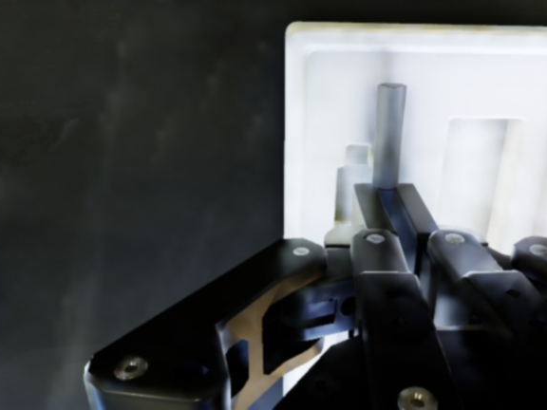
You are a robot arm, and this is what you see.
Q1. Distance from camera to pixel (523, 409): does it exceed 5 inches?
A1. No

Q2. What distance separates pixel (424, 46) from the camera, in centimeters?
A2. 14.9

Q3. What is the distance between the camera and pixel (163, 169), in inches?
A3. 7.3

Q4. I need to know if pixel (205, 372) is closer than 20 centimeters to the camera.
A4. Yes

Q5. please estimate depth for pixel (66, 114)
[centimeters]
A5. 17.9

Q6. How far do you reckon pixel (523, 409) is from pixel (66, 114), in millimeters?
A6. 158

